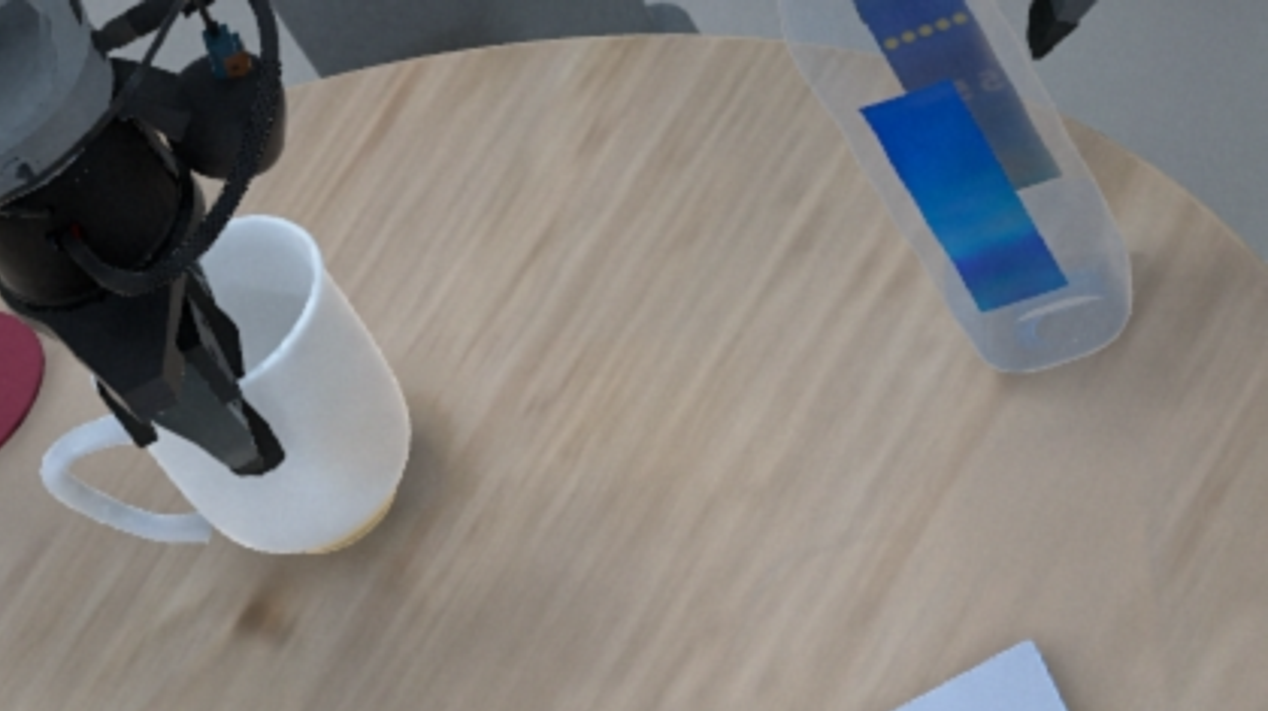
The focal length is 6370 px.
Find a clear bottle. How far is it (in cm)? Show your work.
Pixel: (975, 149)
Edge pixels: (887, 208), (1052, 105)
Size in pixels = sqrt((1052 - 887)**2 + (208 - 105)**2) = 195 px
Real size ~ 6.7 cm
Distance from the camera = focal length * real size / size in pixels = 6370 * 6.7 / 195 = 218.9 cm
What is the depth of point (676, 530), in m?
2.201
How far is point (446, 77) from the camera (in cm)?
242.8
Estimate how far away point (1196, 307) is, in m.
2.148
